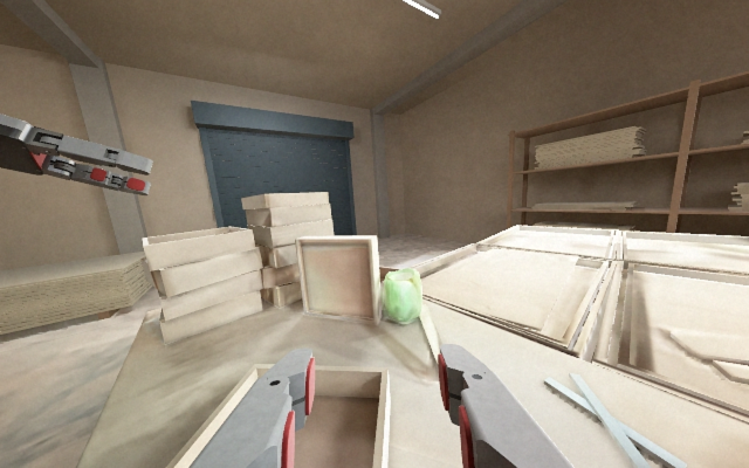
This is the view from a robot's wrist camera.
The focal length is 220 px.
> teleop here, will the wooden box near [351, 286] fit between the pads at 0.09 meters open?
no
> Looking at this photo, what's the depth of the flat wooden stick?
0.510 meters
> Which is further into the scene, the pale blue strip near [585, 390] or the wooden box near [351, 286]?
the wooden box
